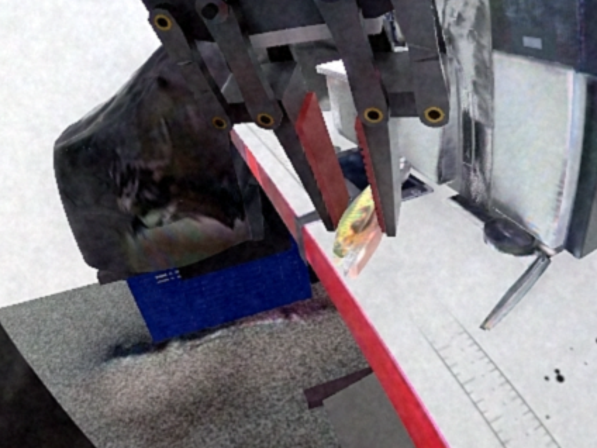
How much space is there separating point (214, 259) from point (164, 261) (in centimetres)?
24.0

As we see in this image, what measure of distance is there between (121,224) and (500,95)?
2.435 feet

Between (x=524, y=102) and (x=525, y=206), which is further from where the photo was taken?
(x=525, y=206)

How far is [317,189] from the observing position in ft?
0.573

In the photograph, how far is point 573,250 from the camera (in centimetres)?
21.8

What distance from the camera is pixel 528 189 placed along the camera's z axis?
0.770 feet

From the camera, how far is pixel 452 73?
0.275 meters

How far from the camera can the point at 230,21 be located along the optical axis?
4.16 inches

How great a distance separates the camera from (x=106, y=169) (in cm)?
73.3

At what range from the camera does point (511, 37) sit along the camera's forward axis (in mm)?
205

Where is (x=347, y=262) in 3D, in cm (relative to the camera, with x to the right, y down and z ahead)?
(2.1, 1.6, 16.8)

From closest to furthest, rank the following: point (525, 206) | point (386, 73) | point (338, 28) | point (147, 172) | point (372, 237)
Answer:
point (338, 28) < point (386, 73) < point (372, 237) < point (525, 206) < point (147, 172)

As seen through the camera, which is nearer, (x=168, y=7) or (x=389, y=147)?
(x=168, y=7)

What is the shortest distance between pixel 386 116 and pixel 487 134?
0.625 feet

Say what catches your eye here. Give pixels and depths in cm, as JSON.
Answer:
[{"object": "yellow orange strip", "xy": [356, 252], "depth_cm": 17.1}]

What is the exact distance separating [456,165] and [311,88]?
0.376m

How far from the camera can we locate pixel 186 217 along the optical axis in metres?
0.792

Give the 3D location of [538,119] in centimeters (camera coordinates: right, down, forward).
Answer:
(14.6, -6.0, 20.8)
